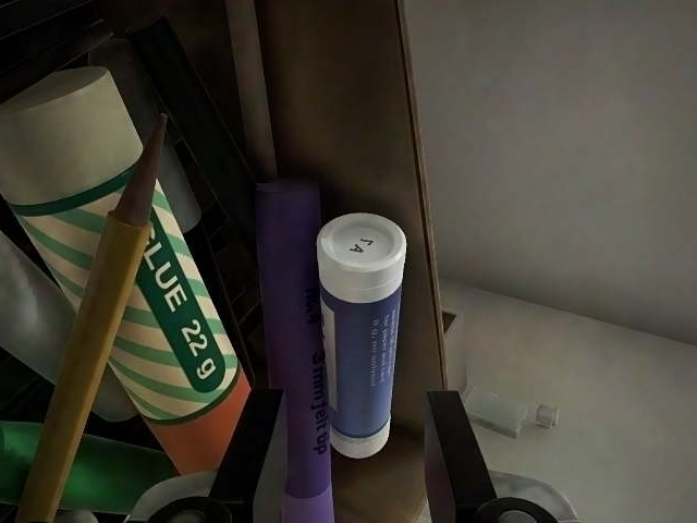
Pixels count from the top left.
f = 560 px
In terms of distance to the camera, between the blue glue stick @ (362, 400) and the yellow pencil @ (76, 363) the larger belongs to the blue glue stick.
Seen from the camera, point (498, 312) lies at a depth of 190 centimeters.
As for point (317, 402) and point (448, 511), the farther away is point (317, 402).
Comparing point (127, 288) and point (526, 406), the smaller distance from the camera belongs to point (127, 288).
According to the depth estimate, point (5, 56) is 14 centimeters from the camera.
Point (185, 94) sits 13 centimeters from the camera.
